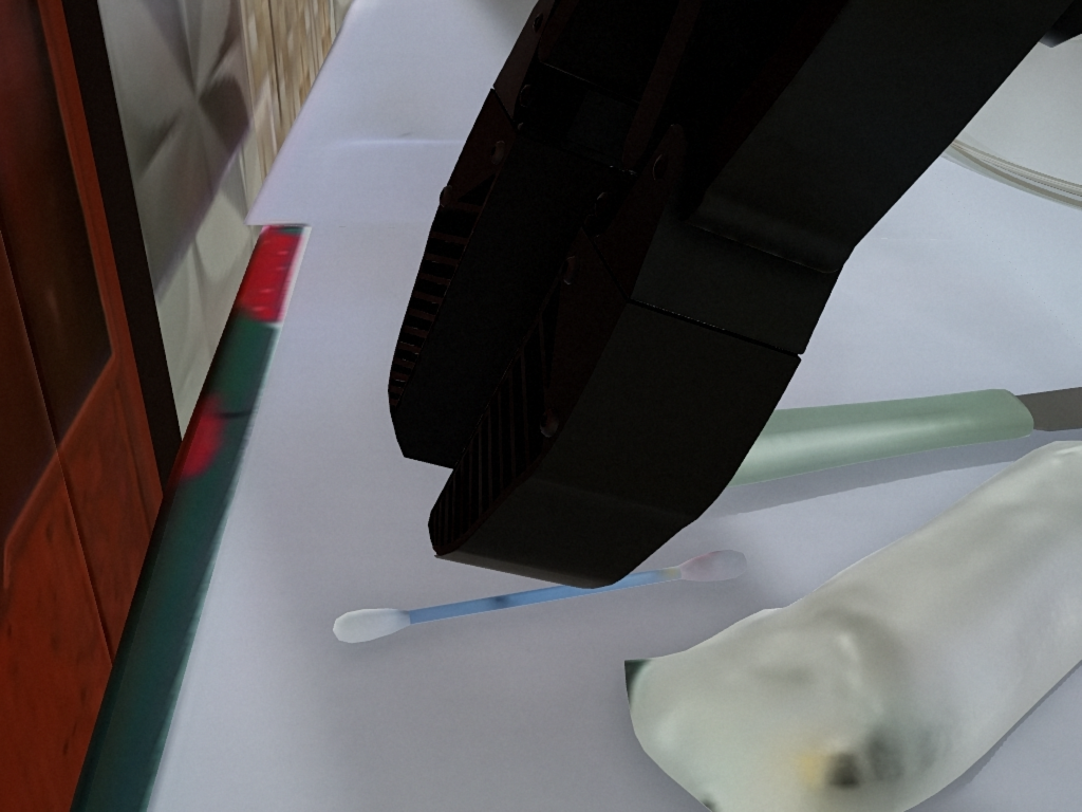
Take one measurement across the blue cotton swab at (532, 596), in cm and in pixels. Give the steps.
Physical span ≈ 7.9 cm
Edge pixels: (332, 630), (745, 560)
Span in pixels = √((745 − 332)² + (630 − 560)²) = 419 px
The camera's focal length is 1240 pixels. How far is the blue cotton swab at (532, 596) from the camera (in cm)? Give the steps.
Distance = focal length × physical span / span in pixels = 1240 × 7.9 / 419 = 23.4 cm
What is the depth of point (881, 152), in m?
0.144
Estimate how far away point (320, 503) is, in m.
0.261
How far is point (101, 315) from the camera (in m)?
0.442
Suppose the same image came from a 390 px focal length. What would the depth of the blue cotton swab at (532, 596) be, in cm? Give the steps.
Distance = focal length × physical span / span in pixels = 390 × 7.9 / 419 = 7.4 cm
